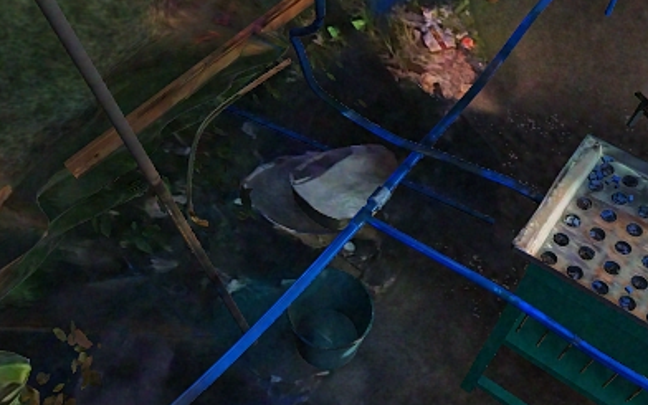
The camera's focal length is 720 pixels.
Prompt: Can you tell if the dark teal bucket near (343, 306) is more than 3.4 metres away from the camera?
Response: No.

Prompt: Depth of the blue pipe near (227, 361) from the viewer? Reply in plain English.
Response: The photo places the blue pipe near (227, 361) at a depth of 1.59 metres.

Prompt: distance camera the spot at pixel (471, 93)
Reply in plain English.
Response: The distance from the camera to the spot at pixel (471, 93) is 1.94 metres.

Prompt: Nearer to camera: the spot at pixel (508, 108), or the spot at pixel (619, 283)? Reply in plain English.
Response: Of the two, the spot at pixel (508, 108) and the spot at pixel (619, 283), the one nearest the camera is the spot at pixel (619, 283).

